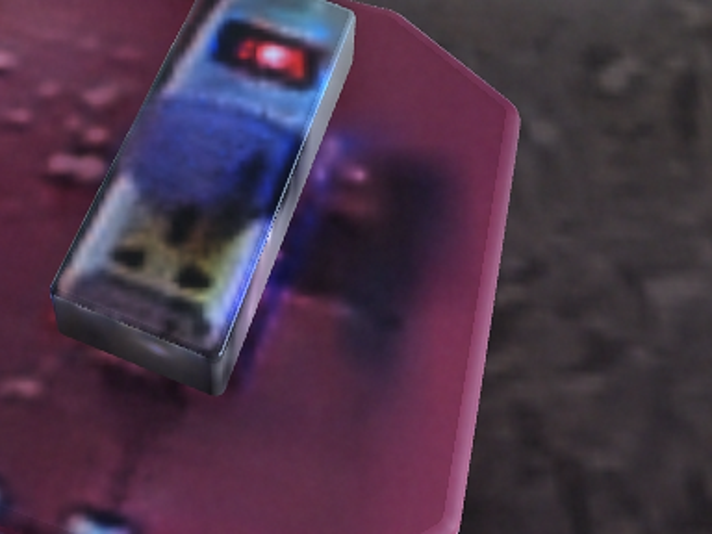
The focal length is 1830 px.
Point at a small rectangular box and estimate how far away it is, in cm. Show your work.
Pixel: (221, 115)
Opposite edges: (124, 141), (294, 207)
Size in pixels = √((294 - 124)² + (207 - 141)²) = 182 px
Real size ≈ 5.3 cm
Distance = focal length · real size / size in pixels = 1830 · 5.3 / 182 = 53.3 cm
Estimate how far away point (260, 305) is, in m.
0.535
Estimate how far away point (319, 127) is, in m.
0.554
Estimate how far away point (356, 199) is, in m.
0.555
